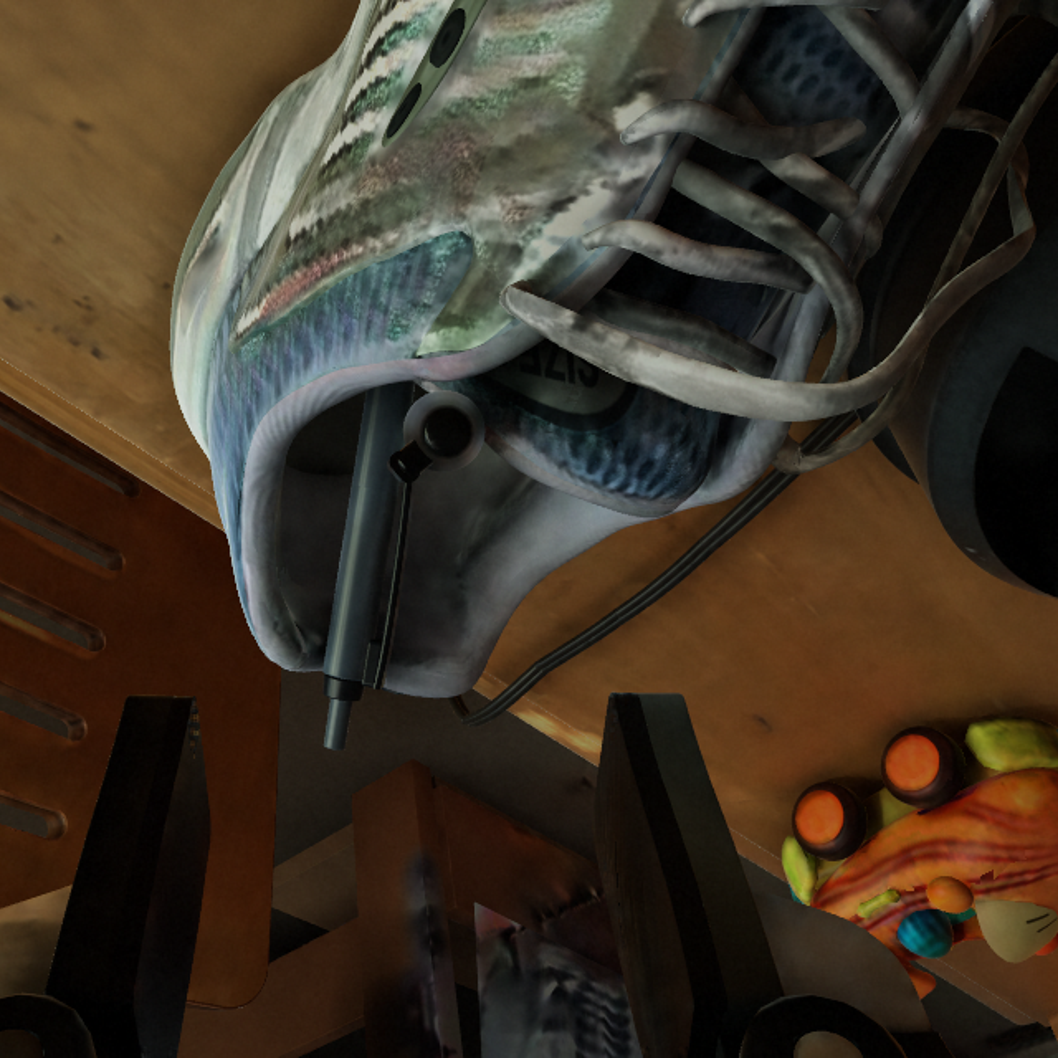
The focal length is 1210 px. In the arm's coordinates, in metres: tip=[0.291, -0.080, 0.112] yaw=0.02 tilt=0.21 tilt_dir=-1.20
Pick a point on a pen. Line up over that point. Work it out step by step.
Pen: at (369, 536)
Where the gripper would land: (355, 261)
Gap right in the image ≈ 0.001 m
Gap up in the image ≈ -0.051 m
Image right, in the arm's axes = (cos(yaw), sin(yaw)) = (cos(0.02), sin(0.02)) = (1.000, 0.020)
Image up, in the arm's axes = (-sin(yaw), cos(yaw)) = (-0.020, 1.000)
Move = gap right × image right + gap up × image up = 0.001 × (1.000, 0.020) + (-0.051) × (-0.020, 1.000) = (0.002, -0.051) m
Goal = tip + move = (0.291, -0.080) + (0.002, -0.051) = (0.293, -0.131) m
Length of the move = √(0.002² + (-0.051)²) = 0.051 m
Lined up before moving (within 0.02 m)? 0.051 ≥ 0.02, so no
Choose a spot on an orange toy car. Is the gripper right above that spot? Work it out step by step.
Orange toy car: at (971, 838)
Where the gripper would land: (355, 261)
Gap right in the image ≈ 0.211 m
Gap up in the image ≈ -0.266 m
Image right, in the arm's axes = (cos(yaw), sin(yaw)) = (cos(0.02), sin(0.02)) = (1.000, 0.020)
Image up, in the arm's axes = (-sin(yaw), cos(yaw)) = (-0.020, 1.000)
Move = gap right × image right + gap up × image up = 0.211 × (1.000, 0.020) + (-0.266) × (-0.020, 1.000) = (0.216, -0.262) m
Goal = tip + move = (0.291, -0.080) + (0.216, -0.262) = (0.507, -0.342) m
Length of the move = √(0.216² + (-0.262)²) = 0.340 m
Lined up (within 0.02 m)? 0.340 ≥ 0.02, so no
